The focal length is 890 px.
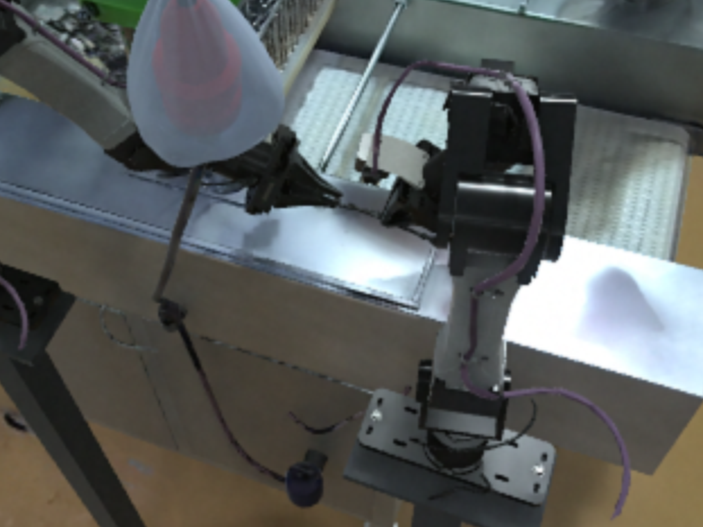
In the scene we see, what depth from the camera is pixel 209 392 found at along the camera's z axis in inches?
58.48

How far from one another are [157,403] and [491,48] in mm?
893

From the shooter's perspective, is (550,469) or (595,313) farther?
(595,313)

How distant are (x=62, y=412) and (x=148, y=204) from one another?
1.233ft

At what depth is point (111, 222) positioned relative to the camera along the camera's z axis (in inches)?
46.97

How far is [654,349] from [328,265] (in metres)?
0.401

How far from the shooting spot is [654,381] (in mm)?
1059

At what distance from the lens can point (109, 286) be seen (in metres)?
1.334

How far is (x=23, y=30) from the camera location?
799mm

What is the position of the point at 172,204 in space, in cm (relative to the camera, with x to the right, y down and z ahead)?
(-24.5, -8.0, 121.0)

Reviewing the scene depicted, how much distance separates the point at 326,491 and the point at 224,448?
21.7 centimetres

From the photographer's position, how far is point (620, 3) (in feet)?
4.719

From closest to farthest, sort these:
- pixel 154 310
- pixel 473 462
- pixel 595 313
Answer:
pixel 473 462
pixel 595 313
pixel 154 310

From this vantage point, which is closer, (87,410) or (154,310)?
(154,310)

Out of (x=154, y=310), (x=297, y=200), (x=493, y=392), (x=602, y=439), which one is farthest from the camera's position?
(x=154, y=310)

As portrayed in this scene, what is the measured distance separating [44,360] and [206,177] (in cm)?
35.3

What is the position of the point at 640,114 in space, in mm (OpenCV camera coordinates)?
(480, -249, 1520)

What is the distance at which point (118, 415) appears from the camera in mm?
1834

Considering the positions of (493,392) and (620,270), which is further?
(620,270)

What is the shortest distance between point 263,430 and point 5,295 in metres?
0.662

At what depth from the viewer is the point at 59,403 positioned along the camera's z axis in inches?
52.45

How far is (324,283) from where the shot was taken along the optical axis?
3.719 feet

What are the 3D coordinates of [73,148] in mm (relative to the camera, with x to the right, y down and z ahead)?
(-405, -168, 1271)
